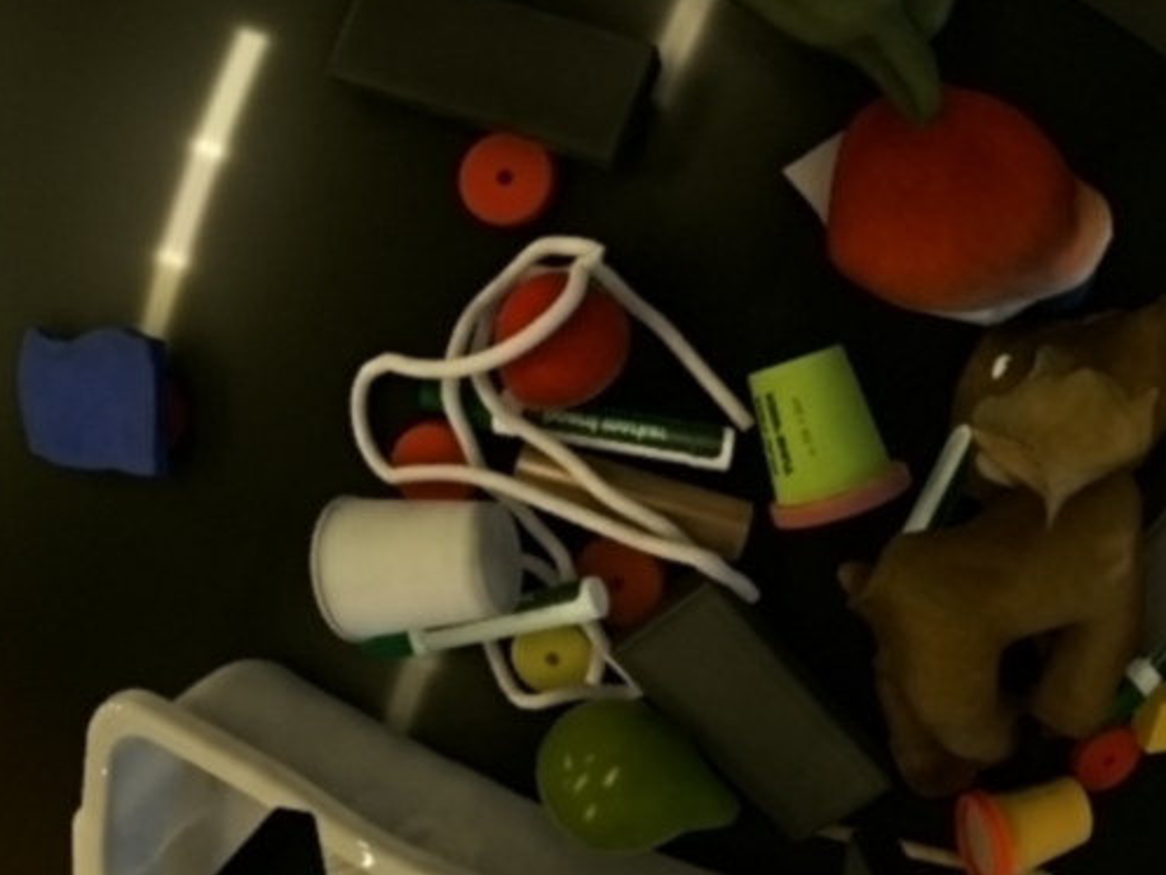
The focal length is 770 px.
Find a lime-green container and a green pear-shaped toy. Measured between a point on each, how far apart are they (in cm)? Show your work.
Lime-green container: pixel (801, 409), depth ≈ 25.5 cm
Green pear-shaped toy: pixel (608, 791), depth ≈ 26.1 cm
Difference in the image plane ≈ 15.6 cm
Depth difference = 26.1 − 25.5 = 0.6 cm
Straight-line distance = √(difference in the image plane² + depth difference²) = √(15.6² + 0.6²) = 15.6 cm
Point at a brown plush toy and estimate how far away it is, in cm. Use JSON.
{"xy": [1068, 489], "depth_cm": 23.0}
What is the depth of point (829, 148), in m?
0.271
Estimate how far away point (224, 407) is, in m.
0.316
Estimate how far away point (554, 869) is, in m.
0.276
